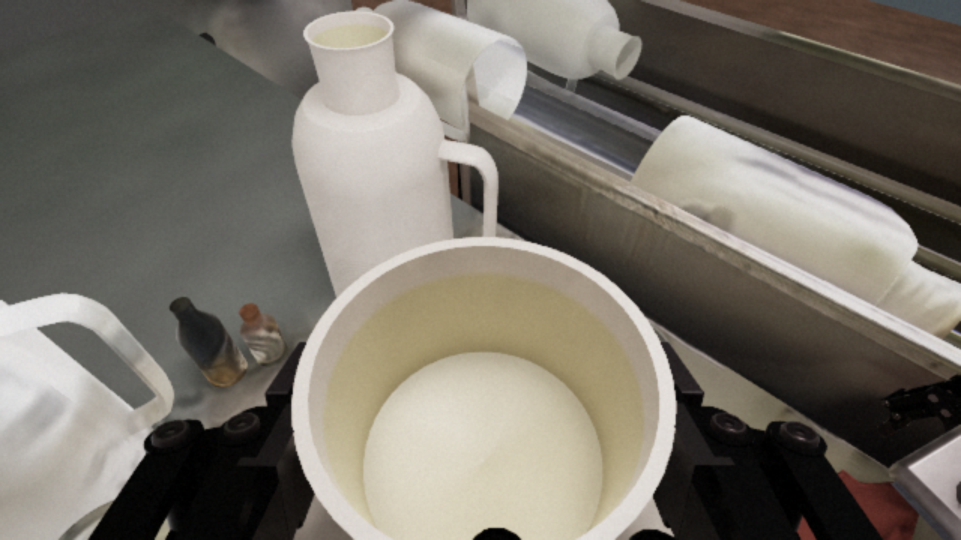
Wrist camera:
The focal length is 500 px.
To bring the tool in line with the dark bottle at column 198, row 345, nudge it left.
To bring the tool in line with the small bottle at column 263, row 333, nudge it left.
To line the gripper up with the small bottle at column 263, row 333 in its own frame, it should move 19.8 centimeters to the left and 17.0 centimeters down.
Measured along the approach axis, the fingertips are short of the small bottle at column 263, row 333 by 31.0 centimeters.
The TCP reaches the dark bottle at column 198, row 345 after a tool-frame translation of 23.7 centimeters to the left, 16.2 centimeters down and 27.6 centimeters forward.
